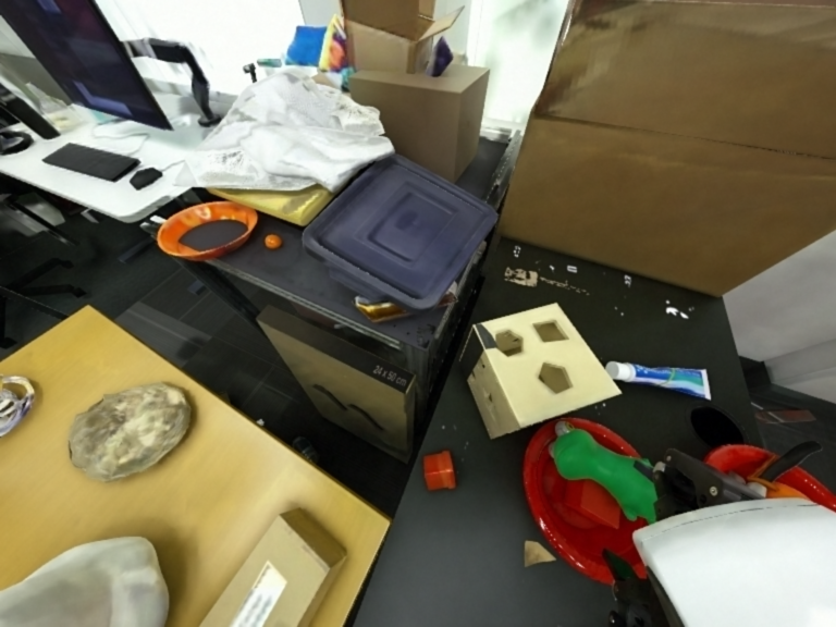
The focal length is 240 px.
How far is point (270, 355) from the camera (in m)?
1.262
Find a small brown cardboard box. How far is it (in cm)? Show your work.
Pixel: (314, 558)
Edge pixels: (243, 562), (314, 613)
Apparent size = √((314 − 243)² + (613 − 562)²) = 87 px
Actual size ≈ 9.6 cm
Distance = focal length × actual size ÷ apparent size = 240 × 9.6 ÷ 87 = 26.5 cm
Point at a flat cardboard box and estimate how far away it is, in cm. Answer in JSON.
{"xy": [357, 406], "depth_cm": 73.5}
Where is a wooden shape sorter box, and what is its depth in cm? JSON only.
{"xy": [546, 383], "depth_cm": 43.2}
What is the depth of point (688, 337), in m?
0.491
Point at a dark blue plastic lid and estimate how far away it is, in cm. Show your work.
Pixel: (398, 222)
Edge pixels: (341, 192), (458, 275)
Apparent size = √((458 − 341)² + (275 − 192)²) = 143 px
Actual size ≈ 26.9 cm
Distance = focal length × actual size ÷ apparent size = 240 × 26.9 ÷ 143 = 45.1 cm
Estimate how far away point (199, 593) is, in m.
0.292
